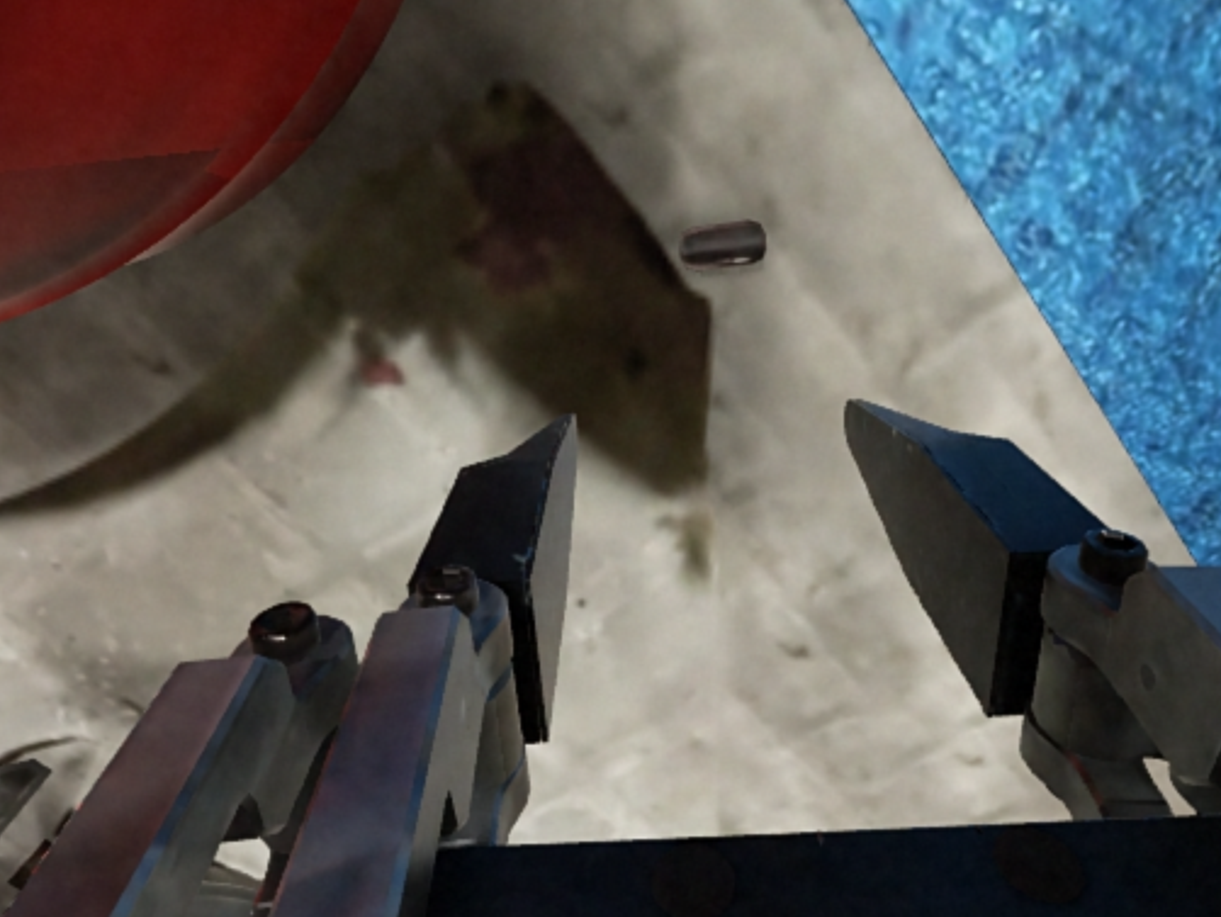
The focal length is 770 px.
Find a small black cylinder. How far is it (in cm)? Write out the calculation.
Position in the image: (726, 242)
Opposite edges: (678, 251), (765, 240)
Apparent span = √((765 − 678)² + (251 − 240)²) = 88 px
Physical span ≈ 4.1 cm
Distance from the camera = focal length × physical span ÷ apparent span = 770 × 4.1 ÷ 88 = 35.9 cm
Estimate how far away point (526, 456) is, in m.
0.103
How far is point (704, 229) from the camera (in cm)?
36.3
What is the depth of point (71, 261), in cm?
27.4
